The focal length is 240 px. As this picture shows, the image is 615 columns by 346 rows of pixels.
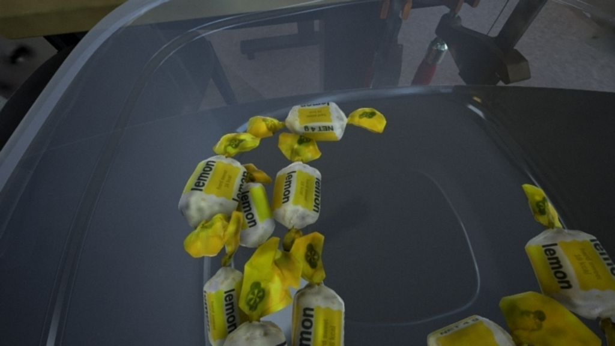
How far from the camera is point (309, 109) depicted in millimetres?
102

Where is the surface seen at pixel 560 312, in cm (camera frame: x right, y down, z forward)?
(6.7, 3.7, 6.3)

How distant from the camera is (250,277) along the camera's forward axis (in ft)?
0.231

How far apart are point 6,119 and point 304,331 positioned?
31.62 inches

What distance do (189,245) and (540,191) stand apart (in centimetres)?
11.7

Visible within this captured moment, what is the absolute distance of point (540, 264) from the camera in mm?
73

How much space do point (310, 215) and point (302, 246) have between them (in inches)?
0.41

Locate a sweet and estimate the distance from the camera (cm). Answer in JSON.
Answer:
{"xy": [259, 297], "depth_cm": 6.6}

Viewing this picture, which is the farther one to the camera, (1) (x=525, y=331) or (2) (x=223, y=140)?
(2) (x=223, y=140)

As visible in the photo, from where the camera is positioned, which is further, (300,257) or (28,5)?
(28,5)

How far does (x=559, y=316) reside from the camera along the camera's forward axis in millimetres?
62

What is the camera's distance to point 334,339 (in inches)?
2.58

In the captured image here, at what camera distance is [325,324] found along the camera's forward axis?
67 millimetres

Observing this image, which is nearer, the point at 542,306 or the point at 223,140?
the point at 542,306

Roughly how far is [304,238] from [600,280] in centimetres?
8.3

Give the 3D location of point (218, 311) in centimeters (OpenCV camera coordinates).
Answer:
(-2.5, 4.0, 6.8)

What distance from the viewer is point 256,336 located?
61 mm

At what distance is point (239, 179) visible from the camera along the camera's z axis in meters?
0.083
